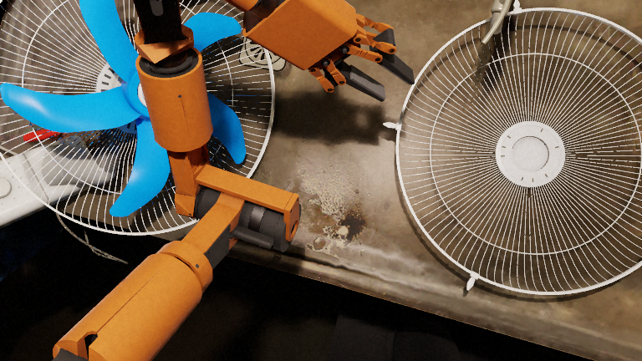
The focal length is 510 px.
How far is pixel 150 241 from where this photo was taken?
187.3 cm

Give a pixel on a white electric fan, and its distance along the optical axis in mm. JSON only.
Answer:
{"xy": [73, 170], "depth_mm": 815}

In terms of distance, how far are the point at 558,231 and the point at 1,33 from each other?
1.054 metres

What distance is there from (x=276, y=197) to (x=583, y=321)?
21.59 inches

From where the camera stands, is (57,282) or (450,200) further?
(57,282)

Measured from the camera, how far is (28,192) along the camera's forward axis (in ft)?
2.696

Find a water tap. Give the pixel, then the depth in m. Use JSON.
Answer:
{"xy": [498, 7], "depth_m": 0.585}

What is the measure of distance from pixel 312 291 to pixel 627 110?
1.222 metres

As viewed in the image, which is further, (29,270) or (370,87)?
(29,270)

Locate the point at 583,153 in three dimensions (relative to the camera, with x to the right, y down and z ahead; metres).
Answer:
(0.418, -0.043, 0.810)

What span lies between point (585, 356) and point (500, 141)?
355 mm

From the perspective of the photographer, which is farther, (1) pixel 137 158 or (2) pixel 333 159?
(2) pixel 333 159

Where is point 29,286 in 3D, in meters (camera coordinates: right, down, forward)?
(-1.104, 0.401, 1.924)

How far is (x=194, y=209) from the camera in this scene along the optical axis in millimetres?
586

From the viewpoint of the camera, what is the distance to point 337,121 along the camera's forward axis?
86.7 cm

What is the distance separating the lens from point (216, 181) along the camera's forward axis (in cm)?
56.3

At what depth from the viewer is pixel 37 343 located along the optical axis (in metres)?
1.903

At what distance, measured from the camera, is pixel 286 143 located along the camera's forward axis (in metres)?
0.877

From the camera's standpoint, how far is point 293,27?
0.498m
